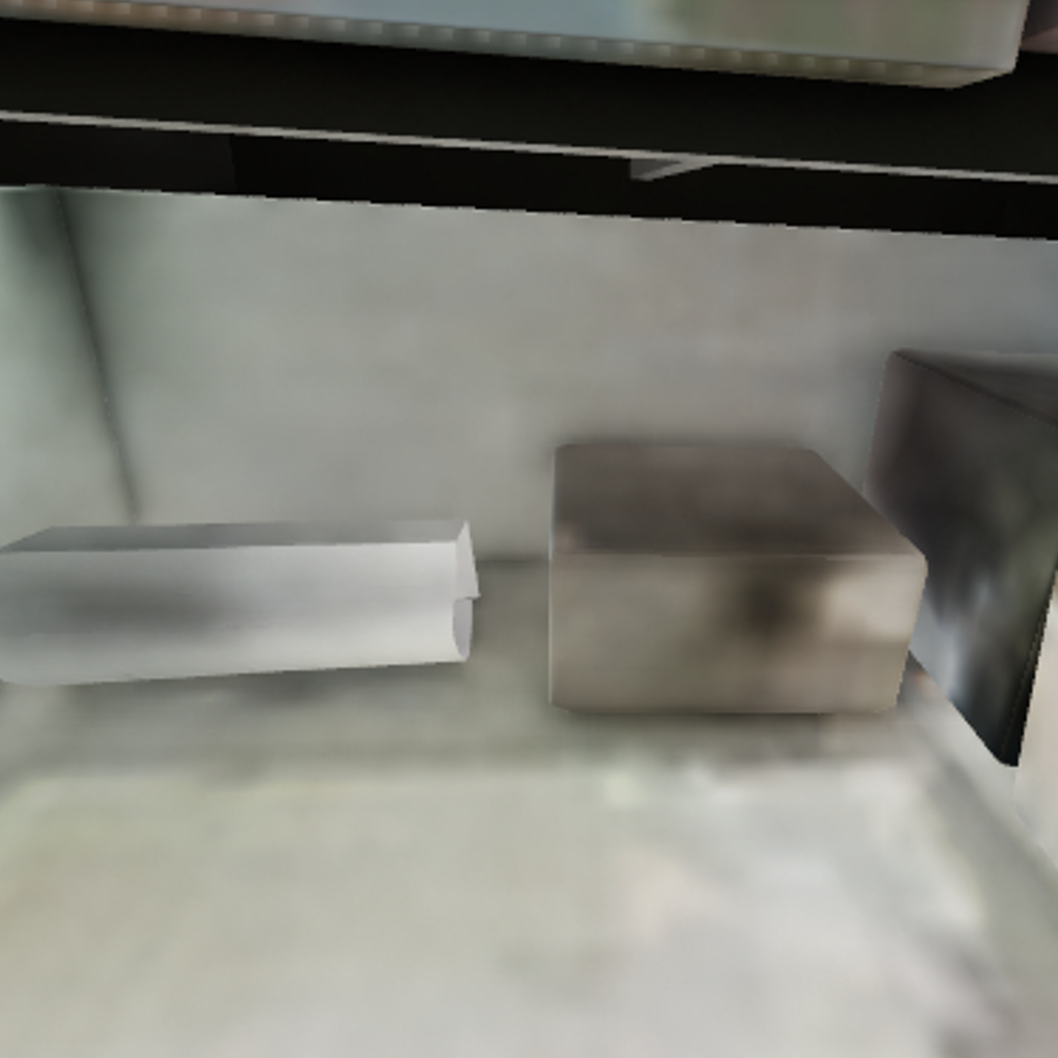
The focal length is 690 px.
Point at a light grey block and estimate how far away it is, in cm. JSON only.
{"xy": [148, 589], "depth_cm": 26.7}
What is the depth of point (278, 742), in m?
0.272
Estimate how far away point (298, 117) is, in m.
0.122
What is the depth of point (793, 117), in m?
0.129
